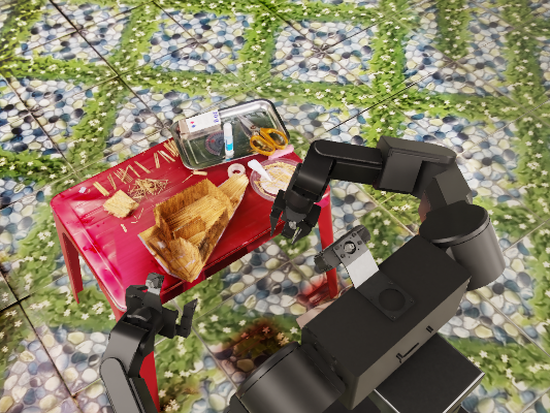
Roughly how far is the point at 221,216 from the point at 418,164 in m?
0.498

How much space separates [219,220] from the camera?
162.9 cm

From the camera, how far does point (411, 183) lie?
1.432m

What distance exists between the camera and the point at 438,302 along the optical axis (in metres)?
1.010

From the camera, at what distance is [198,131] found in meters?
1.889

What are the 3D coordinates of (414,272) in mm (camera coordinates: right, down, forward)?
(218, 102, 1045)

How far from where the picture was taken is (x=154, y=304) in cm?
129.5

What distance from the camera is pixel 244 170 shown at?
179.0 centimetres

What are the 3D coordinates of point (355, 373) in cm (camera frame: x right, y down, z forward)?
(11.3, 23.4, 93.7)

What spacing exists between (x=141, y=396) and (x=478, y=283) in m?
0.620

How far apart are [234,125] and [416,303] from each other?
1041mm

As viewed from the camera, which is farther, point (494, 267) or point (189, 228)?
point (189, 228)

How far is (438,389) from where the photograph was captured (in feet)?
3.425

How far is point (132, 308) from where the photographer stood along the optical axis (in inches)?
50.76

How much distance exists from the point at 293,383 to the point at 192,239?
782 millimetres

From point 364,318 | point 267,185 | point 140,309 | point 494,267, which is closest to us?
point 364,318

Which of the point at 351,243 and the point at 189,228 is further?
the point at 189,228
